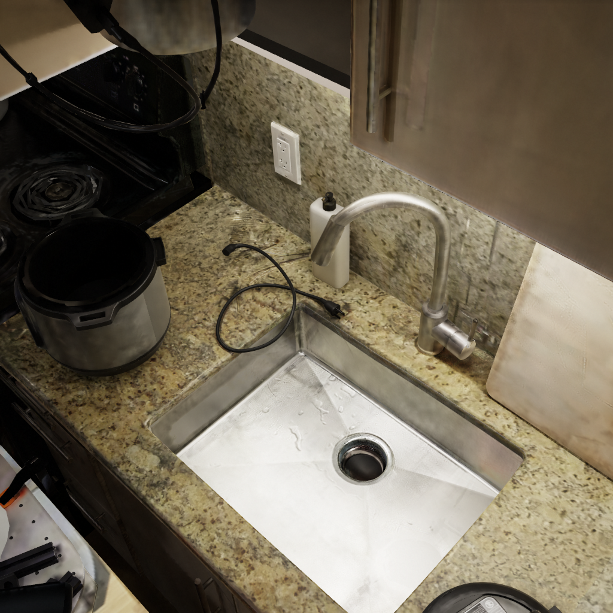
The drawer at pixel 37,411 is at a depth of 1.4 m.
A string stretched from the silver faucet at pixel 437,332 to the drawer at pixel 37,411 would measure 0.7 m.
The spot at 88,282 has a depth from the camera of 1.5 m.
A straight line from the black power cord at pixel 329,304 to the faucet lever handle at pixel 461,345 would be 0.3 m long.
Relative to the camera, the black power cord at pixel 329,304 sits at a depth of 1.5 m.
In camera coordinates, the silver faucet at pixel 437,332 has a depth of 1.4 m.
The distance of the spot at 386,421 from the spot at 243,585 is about 0.5 m.
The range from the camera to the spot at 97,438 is 1.3 m.
